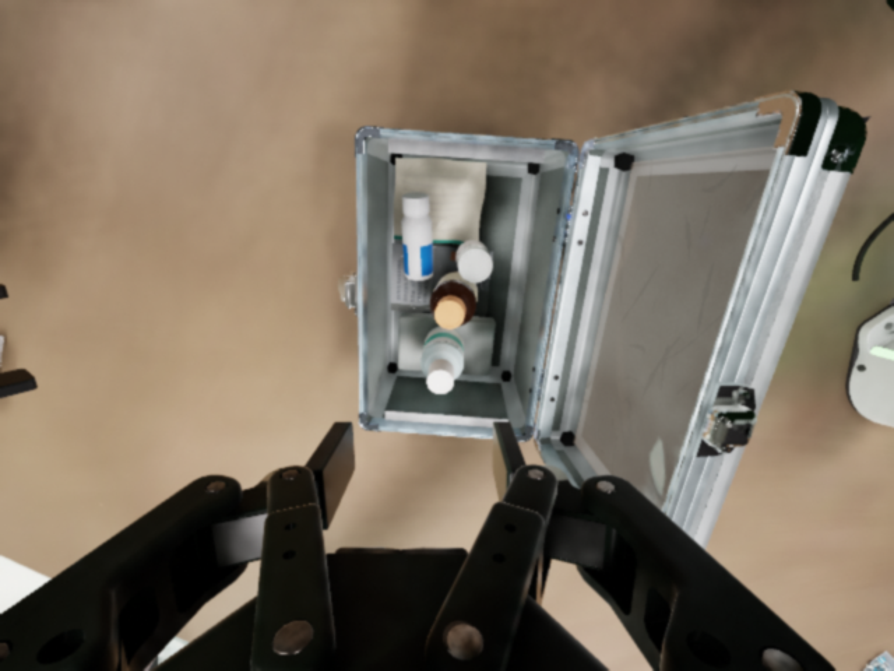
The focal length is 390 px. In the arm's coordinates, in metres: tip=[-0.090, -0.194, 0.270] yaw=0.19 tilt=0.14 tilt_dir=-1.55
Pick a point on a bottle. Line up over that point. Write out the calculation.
Bottle: pixel (415, 235)
Where the gripper would land: (444, 311)
Gap right in the picture ≈ -0.028 m
Gap up in the picture ≈ 0.059 m
Picture right, in the arm's axes = (cos(yaw), sin(yaw)) = (cos(0.19), sin(0.19)) = (0.982, 0.189)
Picture up, in the arm's axes = (-sin(yaw), cos(yaw)) = (-0.189, 0.982)
Move = gap right × picture right + gap up × picture up = -0.028 × (0.982, 0.189) + 0.059 × (-0.189, 0.982) = (-0.039, 0.053) m
Goal = tip + move = (-0.090, -0.194) + (-0.039, 0.053) = (-0.129, -0.141) m
Distance to move = √((-0.039)² + 0.053²) = 0.066 m
Lined up before the move (within 0.02 m)? 0.066 ≥ 0.02, so no
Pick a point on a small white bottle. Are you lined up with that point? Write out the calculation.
Small white bottle: pixel (475, 267)
Where the gripper would land: (444, 311)
Gap right in the picture ≈ 0.028 m
Gap up in the picture ≈ 0.031 m
Picture right, in the arm's axes = (cos(yaw), sin(yaw)) = (cos(0.19), sin(0.19)) = (0.982, 0.189)
Picture up, in the arm's axes = (-sin(yaw), cos(yaw)) = (-0.189, 0.982)
Move = gap right × picture right + gap up × picture up = 0.028 × (0.982, 0.189) + 0.031 × (-0.189, 0.982) = (0.022, 0.036) m
Goal = tip + move = (-0.090, -0.194) + (0.022, 0.036) = (-0.068, -0.158) m
Distance to move = √(0.022² + 0.036²) = 0.042 m
Lined up (within 0.02 m)? 0.042 ≥ 0.02, so no
